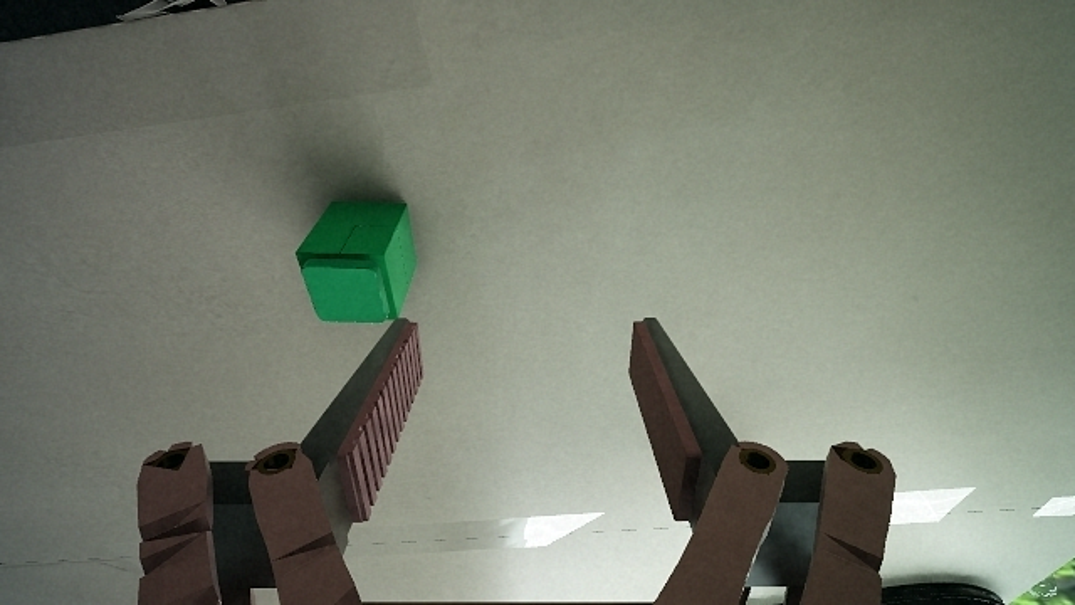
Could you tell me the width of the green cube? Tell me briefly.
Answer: It's about 5.0 cm across.
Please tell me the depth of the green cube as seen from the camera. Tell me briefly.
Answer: Its depth is about 16.9 cm.
